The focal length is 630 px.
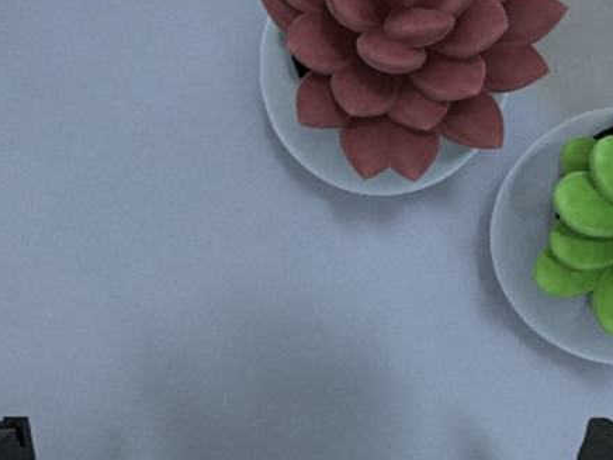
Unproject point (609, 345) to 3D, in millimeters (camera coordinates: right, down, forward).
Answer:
(69, 26, 139)

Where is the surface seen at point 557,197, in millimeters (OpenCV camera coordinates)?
(49, -6, 120)

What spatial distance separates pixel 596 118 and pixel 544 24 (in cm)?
2.5

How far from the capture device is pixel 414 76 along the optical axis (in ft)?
0.44

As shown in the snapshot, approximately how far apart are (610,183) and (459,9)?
4.4cm

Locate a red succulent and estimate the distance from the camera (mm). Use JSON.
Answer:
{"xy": [350, 49], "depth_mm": 136}

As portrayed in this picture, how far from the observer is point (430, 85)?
0.13 metres

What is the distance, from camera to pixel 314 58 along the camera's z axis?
0.13 m

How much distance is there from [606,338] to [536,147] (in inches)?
1.89

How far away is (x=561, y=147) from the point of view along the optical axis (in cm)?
14.2

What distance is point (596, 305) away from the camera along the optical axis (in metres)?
0.13

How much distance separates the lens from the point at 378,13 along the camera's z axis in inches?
5.01

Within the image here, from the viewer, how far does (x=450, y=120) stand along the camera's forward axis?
138mm

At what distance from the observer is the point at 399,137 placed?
0.14 meters
